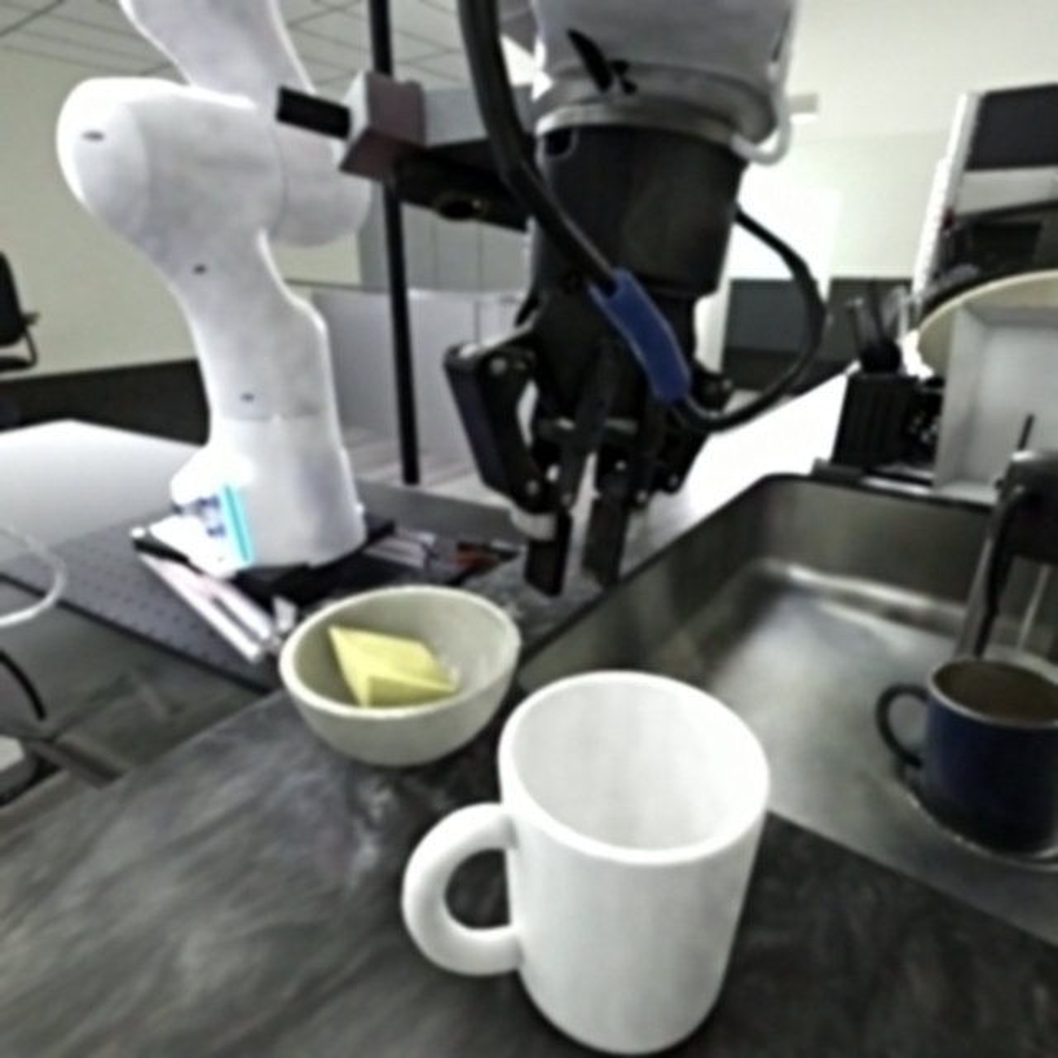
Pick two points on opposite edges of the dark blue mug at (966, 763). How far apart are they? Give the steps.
Physical span ≈ 12.6 cm
Endpoints: (966, 660), (966, 834)
Apparent span = 834 − 660 = 174 px
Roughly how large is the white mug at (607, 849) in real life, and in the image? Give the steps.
Physical span ≈ 11.0 cm
Endpoints: (529, 992), (694, 691)
Apparent span = √((694 − 529)² + (992 − 691)²) = 343 px
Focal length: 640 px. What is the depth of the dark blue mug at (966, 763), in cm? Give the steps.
Distance from the camera = focal length × physical span / apparent span = 640 × 12.6 / 174 = 46.3 cm
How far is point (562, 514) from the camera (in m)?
0.258
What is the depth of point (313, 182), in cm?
53.4
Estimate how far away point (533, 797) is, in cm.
22.8
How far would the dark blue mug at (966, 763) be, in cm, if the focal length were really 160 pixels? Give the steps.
Distance from the camera = focal length × physical span / apparent span = 160 × 12.6 / 174 = 11.6 cm
